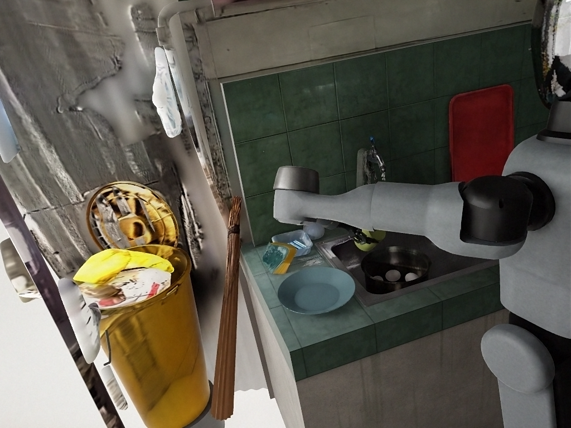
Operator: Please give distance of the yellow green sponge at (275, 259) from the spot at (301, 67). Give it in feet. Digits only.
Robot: 2
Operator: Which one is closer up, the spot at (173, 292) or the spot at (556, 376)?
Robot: spot at (556, 376)
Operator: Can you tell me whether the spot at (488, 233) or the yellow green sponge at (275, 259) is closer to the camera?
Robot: spot at (488, 233)
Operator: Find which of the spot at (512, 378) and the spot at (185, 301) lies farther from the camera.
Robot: spot at (185, 301)
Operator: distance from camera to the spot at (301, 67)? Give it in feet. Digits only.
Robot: 4
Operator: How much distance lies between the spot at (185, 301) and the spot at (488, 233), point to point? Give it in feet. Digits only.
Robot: 4
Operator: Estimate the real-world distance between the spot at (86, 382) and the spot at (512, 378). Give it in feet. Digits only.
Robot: 4
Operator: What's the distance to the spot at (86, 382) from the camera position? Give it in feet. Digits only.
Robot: 4
